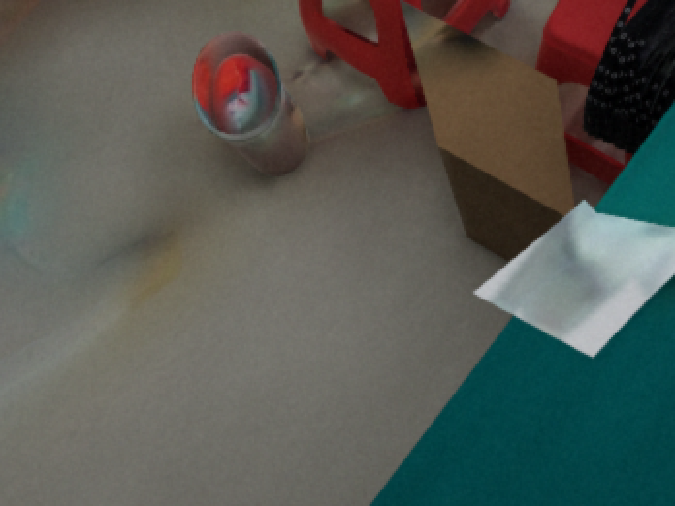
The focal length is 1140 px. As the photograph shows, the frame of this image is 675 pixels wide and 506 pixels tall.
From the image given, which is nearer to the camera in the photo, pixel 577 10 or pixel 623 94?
pixel 623 94

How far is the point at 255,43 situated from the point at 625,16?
0.936 metres

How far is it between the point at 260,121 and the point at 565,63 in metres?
0.729

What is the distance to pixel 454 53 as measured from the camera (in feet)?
7.663

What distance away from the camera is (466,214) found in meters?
2.481

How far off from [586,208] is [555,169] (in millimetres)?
388

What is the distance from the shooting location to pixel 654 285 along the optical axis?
5.581 ft

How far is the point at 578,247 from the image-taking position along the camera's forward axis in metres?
1.762

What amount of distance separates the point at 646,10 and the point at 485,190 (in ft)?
1.580

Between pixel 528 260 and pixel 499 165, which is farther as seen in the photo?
pixel 499 165

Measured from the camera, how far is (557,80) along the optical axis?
234.8cm

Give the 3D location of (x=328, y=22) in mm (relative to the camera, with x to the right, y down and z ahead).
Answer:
(-21, -560, 2760)

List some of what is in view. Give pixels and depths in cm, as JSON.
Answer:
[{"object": "cardboard box", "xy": [511, 189], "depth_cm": 218.1}, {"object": "waste basket", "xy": [245, 70], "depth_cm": 267.4}, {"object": "white sheet", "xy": [594, 274], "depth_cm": 173.7}]

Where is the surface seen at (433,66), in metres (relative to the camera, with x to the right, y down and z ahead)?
(0.198, -0.384, 2.334)

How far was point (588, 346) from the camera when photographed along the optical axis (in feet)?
5.544

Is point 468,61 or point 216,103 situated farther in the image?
point 216,103

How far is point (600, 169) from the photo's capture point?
2494 mm

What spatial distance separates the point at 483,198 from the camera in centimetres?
232.6
